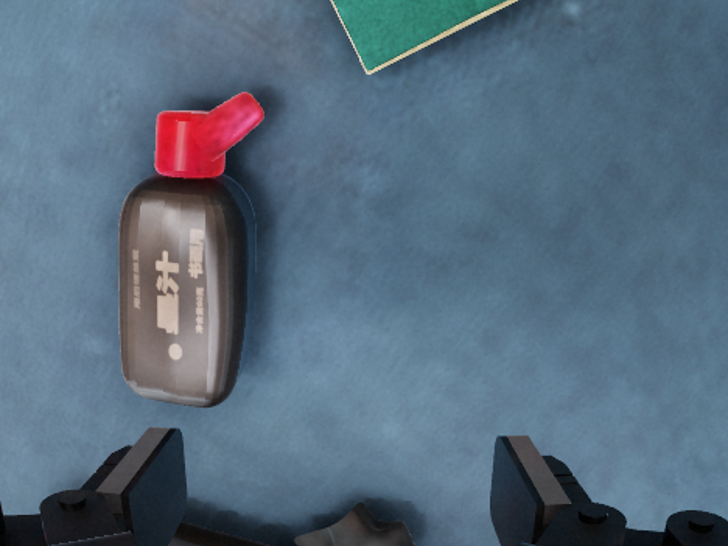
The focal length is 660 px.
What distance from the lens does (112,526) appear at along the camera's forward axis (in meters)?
0.095

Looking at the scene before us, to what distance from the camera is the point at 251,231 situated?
229 millimetres

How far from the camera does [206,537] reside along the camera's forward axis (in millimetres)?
267

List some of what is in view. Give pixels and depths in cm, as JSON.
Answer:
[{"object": "dark brown bottle", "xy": [185, 339], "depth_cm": 22.5}]

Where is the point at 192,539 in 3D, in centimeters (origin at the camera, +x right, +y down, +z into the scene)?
(-7.5, 11.4, 26.4)

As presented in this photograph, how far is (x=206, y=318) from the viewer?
0.729 feet

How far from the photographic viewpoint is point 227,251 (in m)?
0.216

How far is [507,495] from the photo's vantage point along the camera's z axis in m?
0.131

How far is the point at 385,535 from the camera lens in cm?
25.6

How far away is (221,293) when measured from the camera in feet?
0.723

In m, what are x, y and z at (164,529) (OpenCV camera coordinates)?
(-0.042, 0.054, 0.128)
